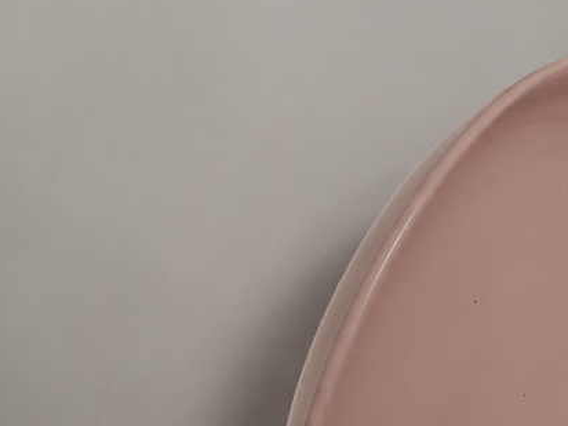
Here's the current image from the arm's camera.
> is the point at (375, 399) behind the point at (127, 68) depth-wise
no
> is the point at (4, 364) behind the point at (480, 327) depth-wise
yes
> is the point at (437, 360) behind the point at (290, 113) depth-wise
no
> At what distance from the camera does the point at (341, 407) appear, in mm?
148 millimeters
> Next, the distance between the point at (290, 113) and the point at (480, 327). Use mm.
105 millimeters
